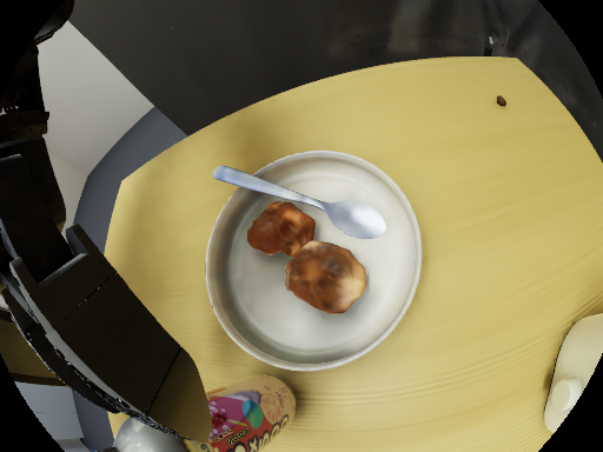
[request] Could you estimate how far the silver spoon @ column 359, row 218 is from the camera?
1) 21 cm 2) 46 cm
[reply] 1)
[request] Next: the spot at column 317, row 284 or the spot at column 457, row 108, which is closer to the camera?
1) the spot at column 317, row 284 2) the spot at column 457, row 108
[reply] 1)
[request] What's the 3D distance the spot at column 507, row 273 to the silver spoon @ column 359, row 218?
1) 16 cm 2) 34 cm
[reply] 1)
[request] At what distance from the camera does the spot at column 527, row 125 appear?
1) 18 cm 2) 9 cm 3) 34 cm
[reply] 1)
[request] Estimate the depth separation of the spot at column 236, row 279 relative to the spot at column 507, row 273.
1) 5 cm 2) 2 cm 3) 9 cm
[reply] 3)
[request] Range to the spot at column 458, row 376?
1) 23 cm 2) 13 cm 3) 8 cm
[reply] 2)
